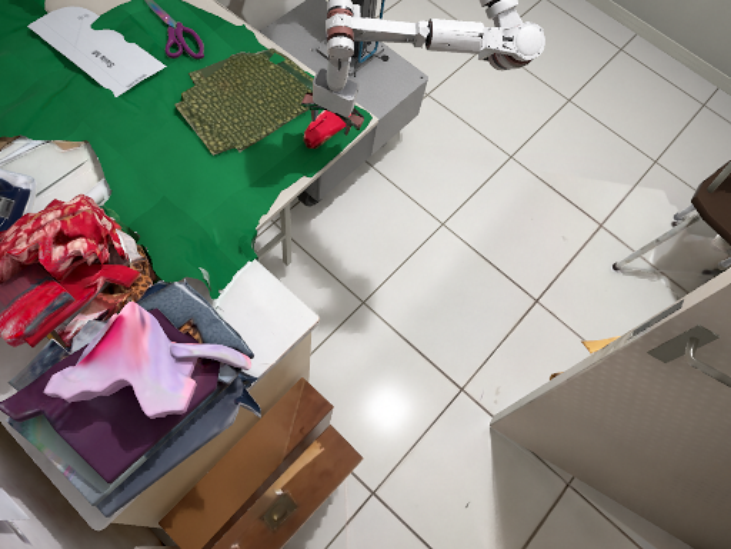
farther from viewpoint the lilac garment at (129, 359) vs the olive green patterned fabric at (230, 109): The olive green patterned fabric.
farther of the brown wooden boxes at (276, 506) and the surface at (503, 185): The surface at (503, 185).
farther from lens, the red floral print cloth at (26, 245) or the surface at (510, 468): The surface at (510, 468).
